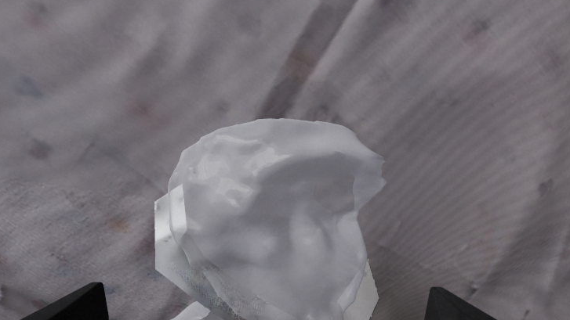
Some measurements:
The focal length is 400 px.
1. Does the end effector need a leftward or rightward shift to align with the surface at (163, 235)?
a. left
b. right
a
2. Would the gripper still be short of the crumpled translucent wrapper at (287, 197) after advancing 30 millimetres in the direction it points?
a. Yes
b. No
b
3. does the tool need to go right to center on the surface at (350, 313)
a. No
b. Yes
b
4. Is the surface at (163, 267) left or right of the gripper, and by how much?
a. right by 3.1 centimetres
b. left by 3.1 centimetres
b
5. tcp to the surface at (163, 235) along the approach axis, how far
1.6 centimetres
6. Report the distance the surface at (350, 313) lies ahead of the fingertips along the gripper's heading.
1.9 centimetres
